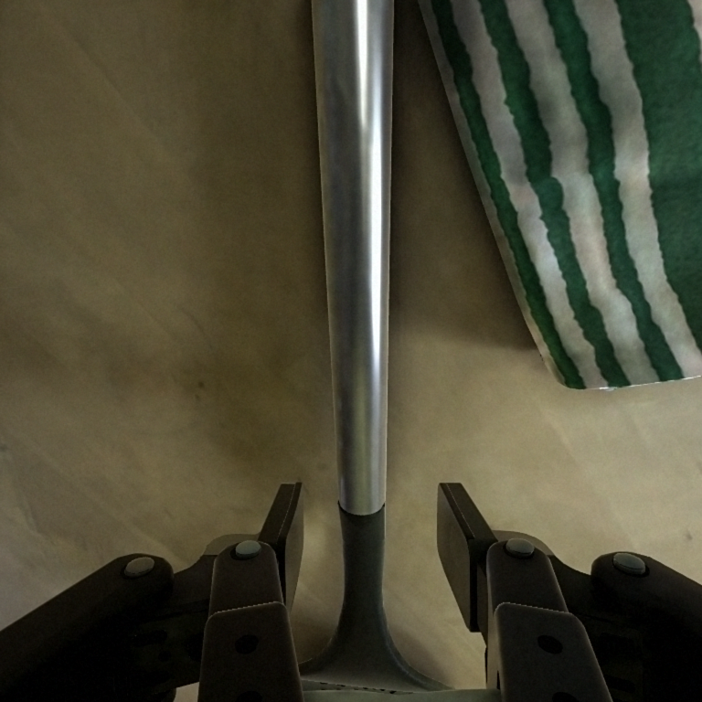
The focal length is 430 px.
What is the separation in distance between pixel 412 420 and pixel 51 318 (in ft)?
0.47

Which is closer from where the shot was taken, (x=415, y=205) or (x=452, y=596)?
(x=415, y=205)

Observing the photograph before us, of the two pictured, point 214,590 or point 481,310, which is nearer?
point 214,590

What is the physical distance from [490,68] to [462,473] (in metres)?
0.14

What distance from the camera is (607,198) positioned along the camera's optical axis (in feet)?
0.34

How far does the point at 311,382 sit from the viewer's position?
0.16 metres

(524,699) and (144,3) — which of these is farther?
(144,3)

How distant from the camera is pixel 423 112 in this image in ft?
0.39

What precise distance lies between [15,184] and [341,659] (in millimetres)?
216

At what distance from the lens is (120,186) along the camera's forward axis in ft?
0.45

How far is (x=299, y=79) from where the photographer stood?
11.7 cm

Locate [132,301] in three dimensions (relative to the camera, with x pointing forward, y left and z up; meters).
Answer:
(0.154, 0.079, 0.018)

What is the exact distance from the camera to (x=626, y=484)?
0.17 metres

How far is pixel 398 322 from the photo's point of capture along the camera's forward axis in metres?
0.15

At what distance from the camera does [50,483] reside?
20.1 centimetres

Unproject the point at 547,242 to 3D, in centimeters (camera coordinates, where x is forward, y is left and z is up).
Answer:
(10.9, -5.0, 2.8)

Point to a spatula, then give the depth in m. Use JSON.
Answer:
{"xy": [356, 215], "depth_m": 0.113}

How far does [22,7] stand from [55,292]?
8.5 centimetres
